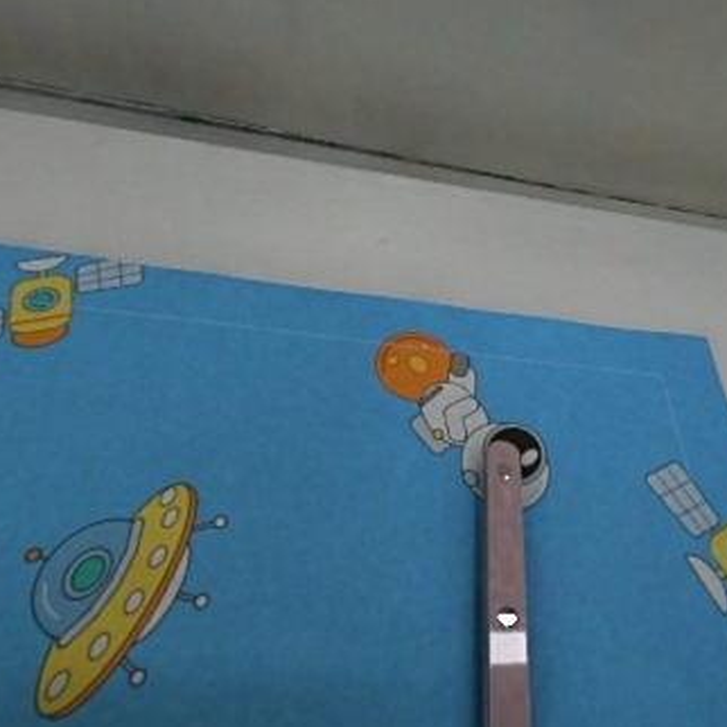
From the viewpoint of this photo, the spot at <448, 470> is 172 millimetres away.
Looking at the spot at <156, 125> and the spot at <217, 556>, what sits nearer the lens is the spot at <217, 556>.
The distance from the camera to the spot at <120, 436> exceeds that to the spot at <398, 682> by 38 millimetres.
